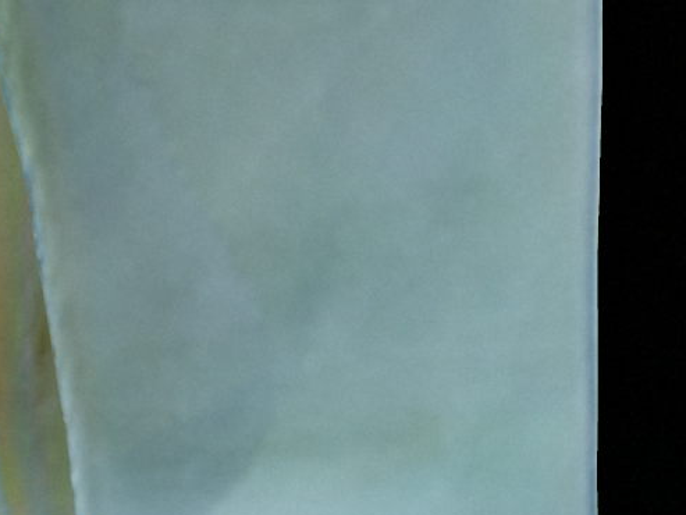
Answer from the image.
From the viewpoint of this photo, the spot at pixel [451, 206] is 9 centimetres away.
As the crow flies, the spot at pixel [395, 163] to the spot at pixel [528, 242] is 2 centimetres.
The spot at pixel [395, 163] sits 9 centimetres from the camera.
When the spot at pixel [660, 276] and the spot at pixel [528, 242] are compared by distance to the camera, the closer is the spot at pixel [528, 242].
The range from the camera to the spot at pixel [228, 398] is 10 centimetres.
